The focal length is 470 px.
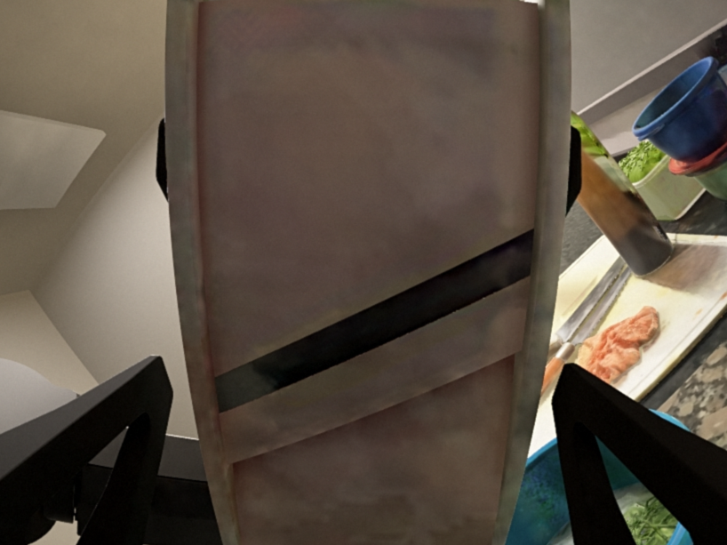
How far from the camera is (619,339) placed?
509mm

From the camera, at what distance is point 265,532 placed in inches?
4.96

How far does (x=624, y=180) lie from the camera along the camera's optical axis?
1.923 ft

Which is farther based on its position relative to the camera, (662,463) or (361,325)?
(361,325)

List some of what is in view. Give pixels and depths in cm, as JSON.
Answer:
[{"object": "orange-handled knife", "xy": [569, 348], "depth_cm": 60.8}, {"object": "white cutting board", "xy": [697, 304], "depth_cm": 44.9}, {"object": "blue bowl", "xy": [704, 99], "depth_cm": 46.0}, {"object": "brown bottle", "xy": [641, 249], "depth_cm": 59.3}]

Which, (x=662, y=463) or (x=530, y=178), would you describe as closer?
(x=662, y=463)

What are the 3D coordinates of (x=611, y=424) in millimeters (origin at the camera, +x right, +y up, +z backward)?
(50, -30, -82)

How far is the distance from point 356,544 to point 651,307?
1.766 feet

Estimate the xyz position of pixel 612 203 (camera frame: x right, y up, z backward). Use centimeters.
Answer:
(34.9, 9.8, -58.9)

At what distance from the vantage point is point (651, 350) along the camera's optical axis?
18.23 inches

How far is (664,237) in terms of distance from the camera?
0.59 meters

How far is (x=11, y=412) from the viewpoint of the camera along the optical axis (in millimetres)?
254

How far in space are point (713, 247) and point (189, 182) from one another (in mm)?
645

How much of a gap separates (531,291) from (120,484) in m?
0.10

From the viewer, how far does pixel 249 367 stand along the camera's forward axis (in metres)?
0.11

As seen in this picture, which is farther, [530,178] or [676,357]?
[676,357]

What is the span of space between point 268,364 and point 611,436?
0.258 feet

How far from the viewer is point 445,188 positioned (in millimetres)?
97
